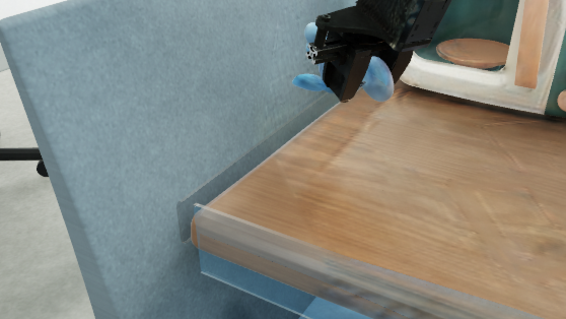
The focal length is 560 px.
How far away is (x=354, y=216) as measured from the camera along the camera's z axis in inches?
14.87

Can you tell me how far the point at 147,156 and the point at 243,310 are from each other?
17.6 centimetres

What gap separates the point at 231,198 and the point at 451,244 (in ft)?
0.503

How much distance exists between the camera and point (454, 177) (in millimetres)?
420

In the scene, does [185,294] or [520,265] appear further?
[185,294]

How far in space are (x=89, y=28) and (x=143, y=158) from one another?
0.295 ft

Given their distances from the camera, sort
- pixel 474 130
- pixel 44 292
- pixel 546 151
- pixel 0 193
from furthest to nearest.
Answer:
pixel 0 193, pixel 44 292, pixel 474 130, pixel 546 151

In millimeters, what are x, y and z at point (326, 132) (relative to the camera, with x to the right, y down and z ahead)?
(38, -24, 491)

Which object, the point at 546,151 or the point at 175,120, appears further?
the point at 546,151

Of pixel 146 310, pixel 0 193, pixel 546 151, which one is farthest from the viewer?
pixel 0 193

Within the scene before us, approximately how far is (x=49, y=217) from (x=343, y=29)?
4.652 ft

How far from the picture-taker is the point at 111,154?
355 millimetres

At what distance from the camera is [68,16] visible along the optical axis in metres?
0.331

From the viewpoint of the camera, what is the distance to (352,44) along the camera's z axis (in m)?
0.348

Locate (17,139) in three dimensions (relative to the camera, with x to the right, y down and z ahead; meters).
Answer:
(-0.937, -0.070, 1.981)

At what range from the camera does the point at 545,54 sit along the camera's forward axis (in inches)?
19.00

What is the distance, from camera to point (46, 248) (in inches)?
56.29

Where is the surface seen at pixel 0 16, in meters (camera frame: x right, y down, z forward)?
(-0.314, -0.158, 0.624)

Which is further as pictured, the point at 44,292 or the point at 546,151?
the point at 44,292

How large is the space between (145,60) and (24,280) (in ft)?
3.704

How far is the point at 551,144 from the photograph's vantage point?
0.463 metres

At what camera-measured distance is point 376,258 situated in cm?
33.9

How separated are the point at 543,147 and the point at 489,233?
0.461 ft
